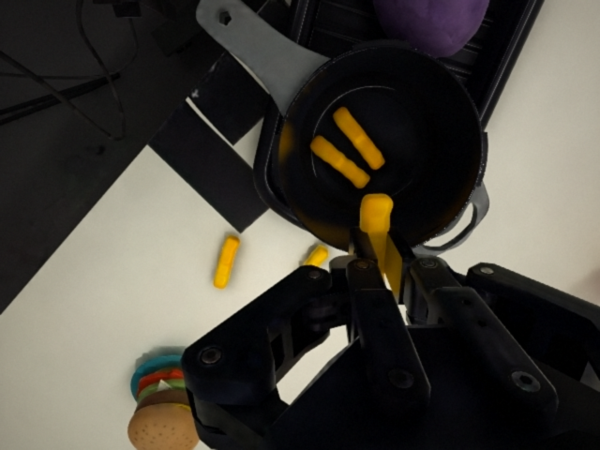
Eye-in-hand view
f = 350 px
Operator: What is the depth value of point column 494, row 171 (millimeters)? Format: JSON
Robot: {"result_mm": 284}
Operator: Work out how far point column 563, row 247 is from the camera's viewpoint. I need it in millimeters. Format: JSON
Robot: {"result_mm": 308}
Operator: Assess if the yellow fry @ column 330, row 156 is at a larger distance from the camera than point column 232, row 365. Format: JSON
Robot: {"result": true}
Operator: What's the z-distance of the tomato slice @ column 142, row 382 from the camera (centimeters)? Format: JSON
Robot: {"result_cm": 34.3}
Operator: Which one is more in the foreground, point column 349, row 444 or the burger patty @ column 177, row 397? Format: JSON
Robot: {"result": "point column 349, row 444"}
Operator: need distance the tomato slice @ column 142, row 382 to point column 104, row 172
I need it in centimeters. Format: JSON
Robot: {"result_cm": 93.9}
